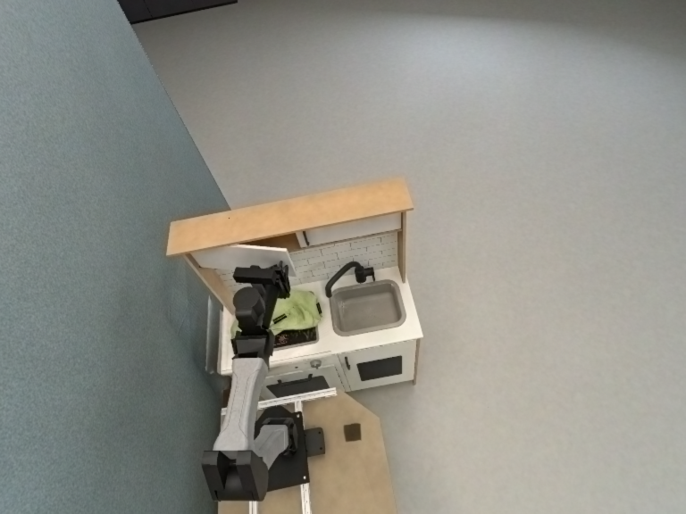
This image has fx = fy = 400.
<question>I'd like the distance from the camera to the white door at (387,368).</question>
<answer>1.46 m</answer>
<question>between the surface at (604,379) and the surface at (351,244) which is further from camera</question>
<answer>The surface at (604,379)</answer>
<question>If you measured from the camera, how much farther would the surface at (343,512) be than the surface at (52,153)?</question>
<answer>0.18 m</answer>
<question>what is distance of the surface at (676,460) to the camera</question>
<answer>1.44 m</answer>
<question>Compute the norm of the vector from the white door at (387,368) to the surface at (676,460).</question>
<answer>1.09 m</answer>
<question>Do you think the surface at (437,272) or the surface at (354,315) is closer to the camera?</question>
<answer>The surface at (354,315)</answer>
